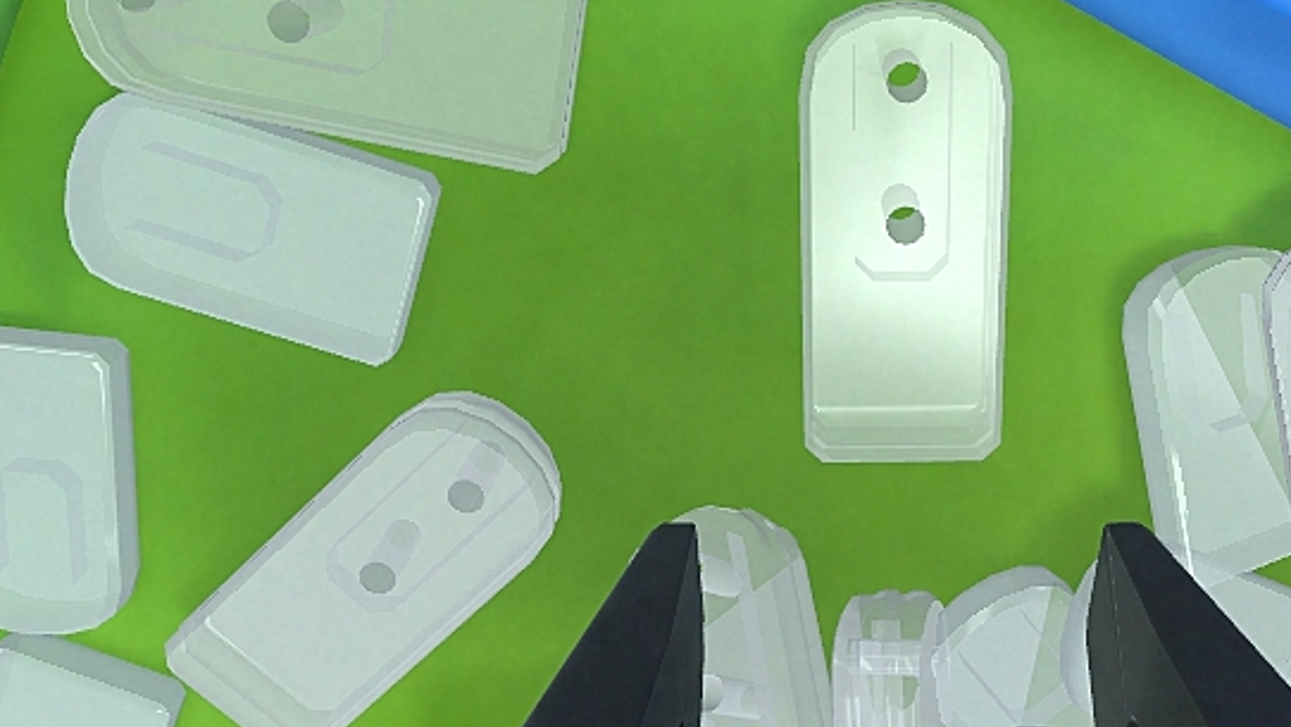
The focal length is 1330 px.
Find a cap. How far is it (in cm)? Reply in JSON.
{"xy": [167, 234], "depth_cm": 13.8}
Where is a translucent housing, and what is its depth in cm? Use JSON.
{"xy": [875, 382], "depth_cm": 14.1}
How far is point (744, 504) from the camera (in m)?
0.156
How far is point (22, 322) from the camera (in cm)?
14.8
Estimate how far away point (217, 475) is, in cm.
15.4
